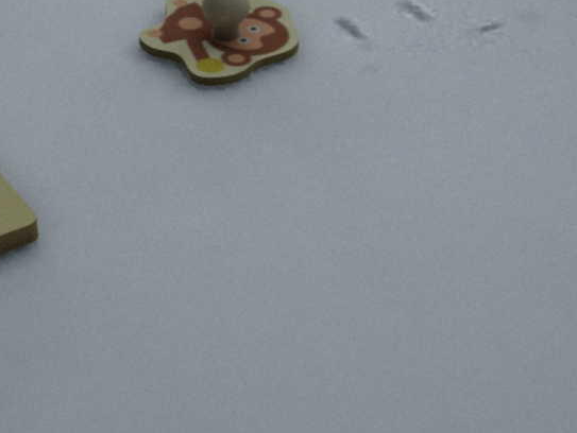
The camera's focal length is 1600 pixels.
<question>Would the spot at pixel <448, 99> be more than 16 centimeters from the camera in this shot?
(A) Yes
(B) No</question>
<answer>(A)</answer>
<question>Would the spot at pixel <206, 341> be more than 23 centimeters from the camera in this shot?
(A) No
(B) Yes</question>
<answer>(B)</answer>
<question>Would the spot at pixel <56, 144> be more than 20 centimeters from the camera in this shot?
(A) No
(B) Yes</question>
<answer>(B)</answer>
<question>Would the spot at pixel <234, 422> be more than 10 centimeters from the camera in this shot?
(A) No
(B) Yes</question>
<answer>(B)</answer>
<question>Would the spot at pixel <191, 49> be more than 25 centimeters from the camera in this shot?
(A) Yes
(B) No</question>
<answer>(A)</answer>
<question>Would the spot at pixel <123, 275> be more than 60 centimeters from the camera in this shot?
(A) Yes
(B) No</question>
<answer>(B)</answer>
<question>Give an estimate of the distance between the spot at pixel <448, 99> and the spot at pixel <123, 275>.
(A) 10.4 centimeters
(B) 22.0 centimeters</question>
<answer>(A)</answer>
